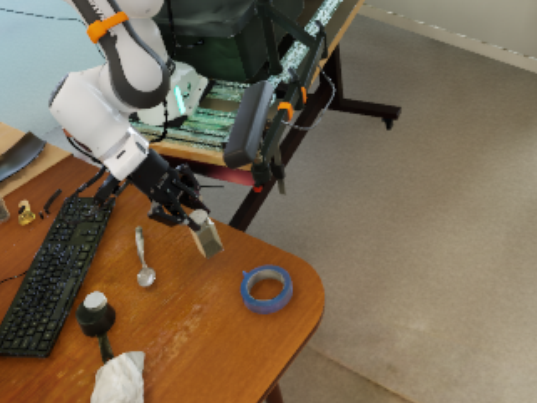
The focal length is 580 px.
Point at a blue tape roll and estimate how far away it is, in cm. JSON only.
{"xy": [256, 305], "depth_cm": 116.8}
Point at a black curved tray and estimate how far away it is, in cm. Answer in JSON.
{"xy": [20, 149], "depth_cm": 163.2}
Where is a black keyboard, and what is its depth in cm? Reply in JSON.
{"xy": [37, 331], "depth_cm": 120.4}
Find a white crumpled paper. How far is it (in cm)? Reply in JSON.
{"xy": [126, 368], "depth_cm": 108.1}
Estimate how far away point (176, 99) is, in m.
1.492
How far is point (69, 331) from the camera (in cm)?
121.7
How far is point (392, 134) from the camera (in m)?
2.689
